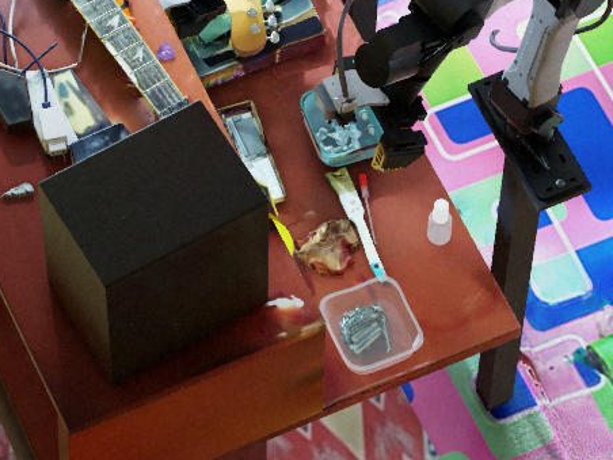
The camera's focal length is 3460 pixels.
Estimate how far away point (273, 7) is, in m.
4.748
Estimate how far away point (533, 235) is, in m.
4.890
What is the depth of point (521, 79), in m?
4.501
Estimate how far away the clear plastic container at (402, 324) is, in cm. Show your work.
Real size ~ 11.9 cm
Opposite edges: (353, 286), (391, 364)
Apparent size = sqrt((391 - 353)**2 + (364 - 286)**2) = 87 px
Depth = focal length * real size / apparent size = 3460 * 11.9 / 87 = 473.3 cm
